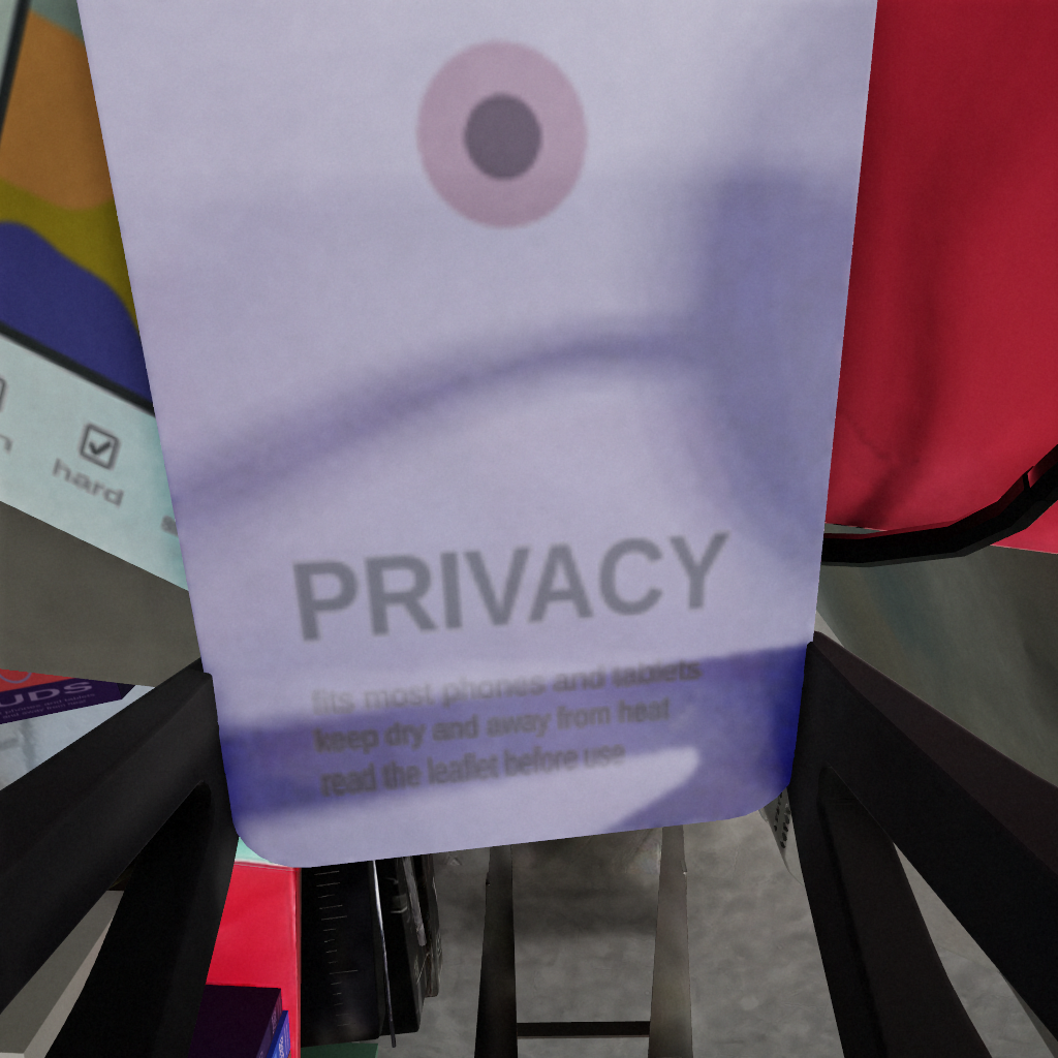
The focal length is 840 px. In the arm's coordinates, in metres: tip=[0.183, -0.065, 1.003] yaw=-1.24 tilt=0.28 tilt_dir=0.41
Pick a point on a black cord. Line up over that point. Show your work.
Black cord: at (983, 521)
Going straight down, the gripper lands at: (544, 292)
Error right in the picture: about 0.051 m
Error up in the picture: about 0.019 m (measured in the arm's xy plane; from this camera angle, the point appears below the landing spot)
Picture right, in the arm's axes = (cos(yaw), sin(yaw)) = (cos(-1.24), sin(-1.24)) = (0.325, -0.946)
Picture up, in the arm's axes = (-sin(yaw), cos(yaw)) = (0.946, 0.325)
Move = error right * picture right + error up * picture up = 0.051 * (0.325, -0.946) + 0.019 * (0.946, 0.325) = (0.035, -0.042) m
Target = tip + move = (0.183, -0.065) + (0.035, -0.042) = (0.218, -0.107) m
Distance to move = sqrt(0.035^2 + (-0.042)^2) = 0.055 m
Already lined up (within 0.02 m)? 0.055 >= 0.02, so no
